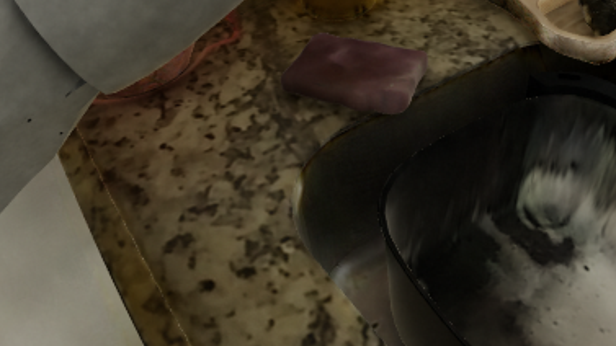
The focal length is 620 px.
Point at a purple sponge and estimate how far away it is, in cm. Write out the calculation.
Position in the image: (352, 67)
Edges: (294, 61), (416, 86)
Size in pixels = sqrt((416 - 294)^2 + (86 - 61)^2) = 125 px
Physical size ≈ 9.1 cm
Depth = focal length * physical size / size in pixels = 620 * 9.1 / 125 = 45.1 cm
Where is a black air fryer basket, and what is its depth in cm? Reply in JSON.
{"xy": [559, 309], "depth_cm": 45.1}
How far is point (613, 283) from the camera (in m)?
0.458
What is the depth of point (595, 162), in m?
0.465
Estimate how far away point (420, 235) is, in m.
0.476
